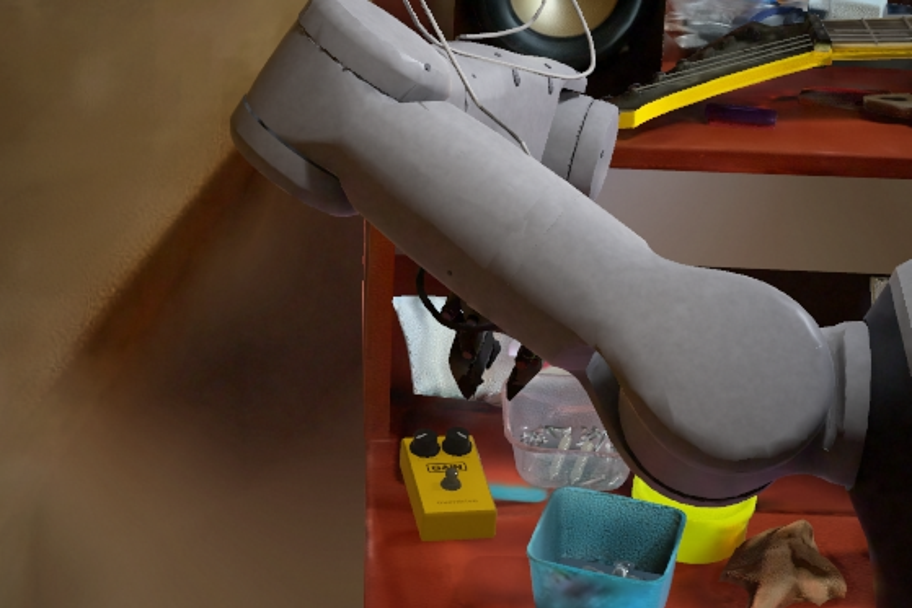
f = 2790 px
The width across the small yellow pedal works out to 0.06 metres.
